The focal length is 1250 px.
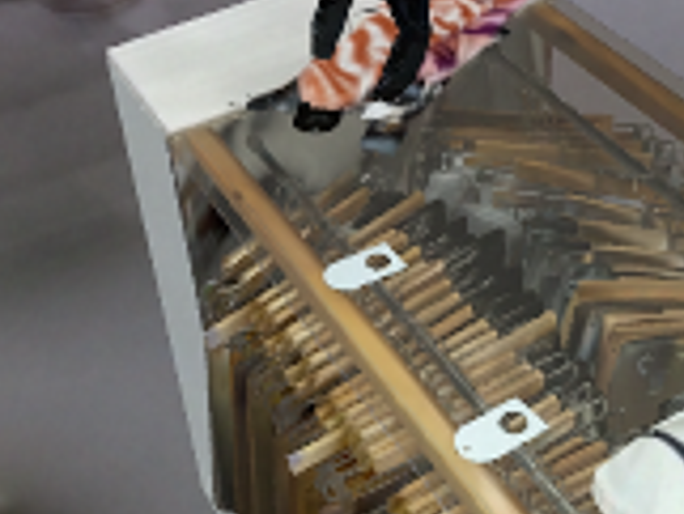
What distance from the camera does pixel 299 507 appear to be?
4.643 feet

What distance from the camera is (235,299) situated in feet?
5.315

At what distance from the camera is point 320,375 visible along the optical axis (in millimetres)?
1442

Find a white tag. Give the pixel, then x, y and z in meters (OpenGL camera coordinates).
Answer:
(469, 439), at (0.122, -0.176, -1.208)

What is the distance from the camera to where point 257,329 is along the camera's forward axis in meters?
1.540

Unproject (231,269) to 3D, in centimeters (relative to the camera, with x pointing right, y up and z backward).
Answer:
(-14.5, -1.8, -162.6)

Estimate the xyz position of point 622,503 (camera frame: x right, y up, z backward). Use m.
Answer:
(0.246, -0.219, -1.120)

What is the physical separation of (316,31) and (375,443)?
1.490 ft

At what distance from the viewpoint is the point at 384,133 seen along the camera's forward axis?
5.214 ft

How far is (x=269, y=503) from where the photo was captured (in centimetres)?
157.8

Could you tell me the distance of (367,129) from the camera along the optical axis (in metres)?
1.600

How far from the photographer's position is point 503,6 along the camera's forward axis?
1.782 meters
